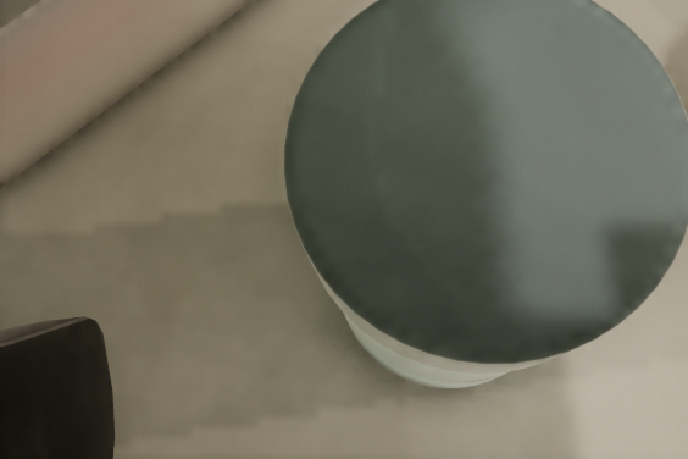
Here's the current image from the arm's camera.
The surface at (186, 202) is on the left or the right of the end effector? Left.
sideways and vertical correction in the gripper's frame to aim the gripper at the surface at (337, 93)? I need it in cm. Move 1.0 cm to the left and 2.2 cm up.
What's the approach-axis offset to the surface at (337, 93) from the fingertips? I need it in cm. About 1.8 cm along the axis.
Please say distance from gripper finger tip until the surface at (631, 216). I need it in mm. Something like 24 mm.
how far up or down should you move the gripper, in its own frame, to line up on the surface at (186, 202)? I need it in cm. You'd move 1.3 cm down.
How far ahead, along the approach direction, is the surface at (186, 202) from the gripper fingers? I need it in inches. Looks like 3.1 in.
